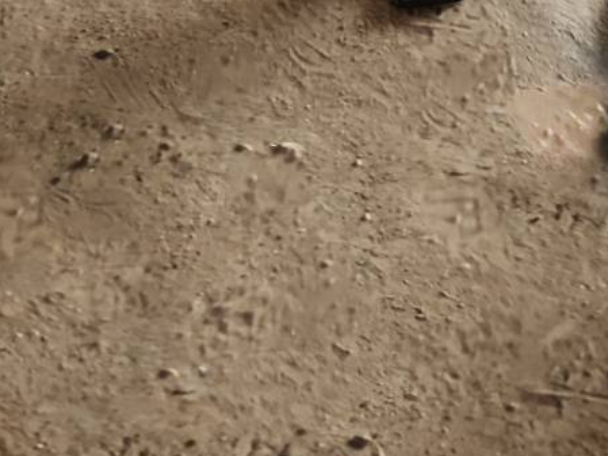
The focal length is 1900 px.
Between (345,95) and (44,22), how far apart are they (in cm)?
28.7

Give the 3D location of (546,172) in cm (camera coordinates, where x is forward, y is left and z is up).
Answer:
(163.9, -21.0, 4.8)

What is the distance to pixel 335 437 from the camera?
4.616 feet

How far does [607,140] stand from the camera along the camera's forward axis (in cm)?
167.6

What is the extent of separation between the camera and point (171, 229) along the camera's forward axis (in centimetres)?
155.8

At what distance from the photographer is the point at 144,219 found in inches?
61.56

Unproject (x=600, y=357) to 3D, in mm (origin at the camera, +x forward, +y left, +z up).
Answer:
(1483, -232, -102)

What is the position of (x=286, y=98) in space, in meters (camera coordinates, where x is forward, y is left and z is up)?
(1.687, 0.016, 0.116)

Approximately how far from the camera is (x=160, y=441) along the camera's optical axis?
139.6cm

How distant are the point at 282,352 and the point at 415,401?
0.361 feet

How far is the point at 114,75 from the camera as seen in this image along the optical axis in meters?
1.693

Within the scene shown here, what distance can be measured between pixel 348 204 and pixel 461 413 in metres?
0.240

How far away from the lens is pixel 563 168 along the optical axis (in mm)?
1644

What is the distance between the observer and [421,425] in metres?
1.421

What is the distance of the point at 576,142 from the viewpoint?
1.669m

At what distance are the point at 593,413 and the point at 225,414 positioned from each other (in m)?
0.279
